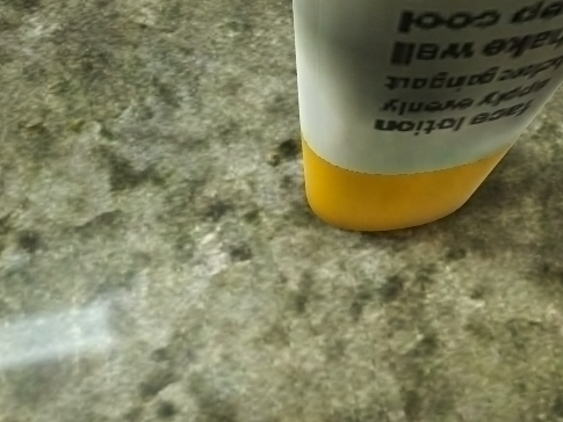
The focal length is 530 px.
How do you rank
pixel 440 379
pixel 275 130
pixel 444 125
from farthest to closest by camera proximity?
pixel 275 130, pixel 440 379, pixel 444 125

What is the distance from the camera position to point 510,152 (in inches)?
4.67

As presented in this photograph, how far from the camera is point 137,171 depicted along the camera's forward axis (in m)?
0.120

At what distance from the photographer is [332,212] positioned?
10.6 cm

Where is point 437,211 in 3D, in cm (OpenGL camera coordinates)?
(3.2, 0.0, -10.5)

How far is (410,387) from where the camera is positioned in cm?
10.0

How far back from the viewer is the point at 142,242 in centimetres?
11.4

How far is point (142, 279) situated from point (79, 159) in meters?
0.033

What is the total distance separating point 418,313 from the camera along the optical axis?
0.105 meters

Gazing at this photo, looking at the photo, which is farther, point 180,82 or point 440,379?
point 180,82

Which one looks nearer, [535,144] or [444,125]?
[444,125]

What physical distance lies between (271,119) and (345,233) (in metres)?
0.033

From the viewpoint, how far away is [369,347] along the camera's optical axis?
0.103 meters

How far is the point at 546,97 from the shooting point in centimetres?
7.3

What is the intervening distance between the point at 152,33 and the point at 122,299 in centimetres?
6.8

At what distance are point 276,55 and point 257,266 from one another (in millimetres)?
54

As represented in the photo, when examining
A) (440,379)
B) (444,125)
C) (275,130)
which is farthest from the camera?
(275,130)

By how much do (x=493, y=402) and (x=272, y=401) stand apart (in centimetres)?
4.3

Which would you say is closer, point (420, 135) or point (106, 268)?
point (420, 135)

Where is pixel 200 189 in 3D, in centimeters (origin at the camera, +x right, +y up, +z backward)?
(-1.8, 0.5, -11.8)

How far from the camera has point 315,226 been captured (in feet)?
0.373

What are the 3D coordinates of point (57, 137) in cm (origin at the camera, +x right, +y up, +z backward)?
(-5.1, 1.7, -12.5)

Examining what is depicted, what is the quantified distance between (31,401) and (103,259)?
30 mm
